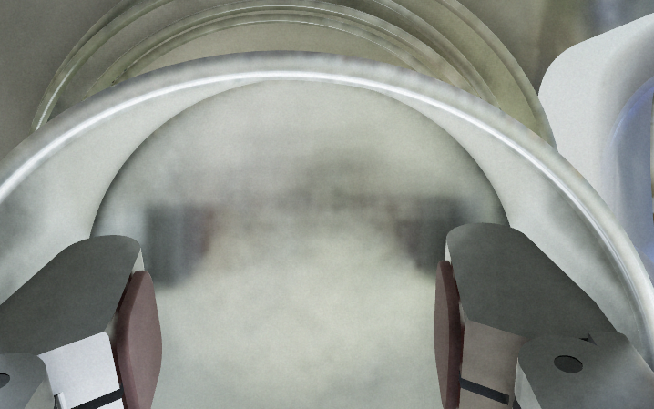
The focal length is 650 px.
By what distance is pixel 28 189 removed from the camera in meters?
0.128

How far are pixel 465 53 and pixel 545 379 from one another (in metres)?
0.152

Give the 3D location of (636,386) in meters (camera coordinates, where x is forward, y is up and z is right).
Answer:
(0.110, -0.031, 0.053)

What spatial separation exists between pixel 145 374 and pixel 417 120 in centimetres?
10.1

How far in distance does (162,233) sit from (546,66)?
182mm

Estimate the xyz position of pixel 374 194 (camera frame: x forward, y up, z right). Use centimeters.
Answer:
(19.3, 0.3, 1.4)

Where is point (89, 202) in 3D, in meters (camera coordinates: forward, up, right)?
(0.183, 0.001, -0.067)

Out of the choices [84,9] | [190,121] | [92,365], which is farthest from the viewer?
[84,9]

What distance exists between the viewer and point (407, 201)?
19.4 centimetres

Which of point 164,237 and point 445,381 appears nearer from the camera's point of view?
point 445,381

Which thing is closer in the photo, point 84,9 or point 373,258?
point 373,258

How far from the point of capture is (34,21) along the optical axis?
277 millimetres

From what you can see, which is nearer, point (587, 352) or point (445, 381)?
point (587, 352)

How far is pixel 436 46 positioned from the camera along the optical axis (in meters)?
0.231

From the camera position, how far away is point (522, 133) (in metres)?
0.113

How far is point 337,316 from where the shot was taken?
0.203 metres

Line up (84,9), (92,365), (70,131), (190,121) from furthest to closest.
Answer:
1. (84,9)
2. (190,121)
3. (92,365)
4. (70,131)

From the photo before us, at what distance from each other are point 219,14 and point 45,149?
0.121 m

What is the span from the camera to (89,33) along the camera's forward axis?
23.2 centimetres

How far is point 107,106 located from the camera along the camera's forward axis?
111mm

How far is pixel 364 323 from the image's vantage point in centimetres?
20.4

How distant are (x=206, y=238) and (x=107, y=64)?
3.21 inches
